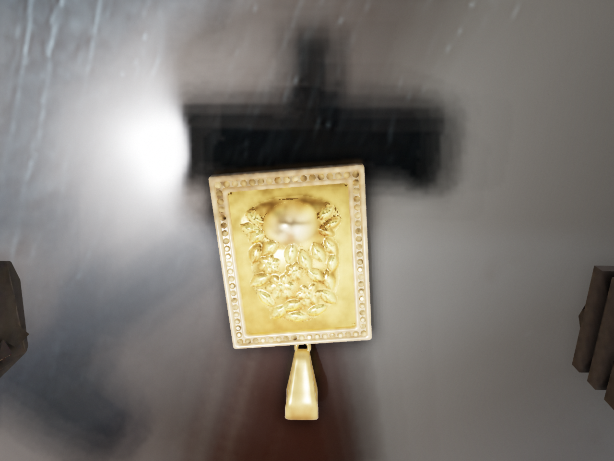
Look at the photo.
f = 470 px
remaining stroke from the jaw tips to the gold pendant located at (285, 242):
2 inches
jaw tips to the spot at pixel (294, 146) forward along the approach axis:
2 inches
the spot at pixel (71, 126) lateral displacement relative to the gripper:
2 inches left
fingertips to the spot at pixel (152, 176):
2 inches left, then 0 inches up, then 2 inches forward
